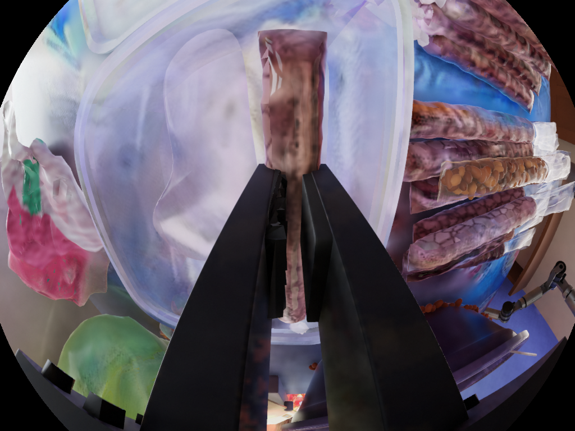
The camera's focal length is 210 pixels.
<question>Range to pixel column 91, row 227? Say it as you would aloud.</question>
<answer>nine centimetres</answer>
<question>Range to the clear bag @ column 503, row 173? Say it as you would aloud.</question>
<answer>seven centimetres</answer>
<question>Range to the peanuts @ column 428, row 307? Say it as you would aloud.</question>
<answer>seventeen centimetres</answer>
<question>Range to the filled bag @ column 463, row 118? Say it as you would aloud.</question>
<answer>eight centimetres</answer>
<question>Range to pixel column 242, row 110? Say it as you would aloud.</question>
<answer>nine centimetres</answer>
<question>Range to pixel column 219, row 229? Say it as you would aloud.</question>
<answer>twelve centimetres</answer>
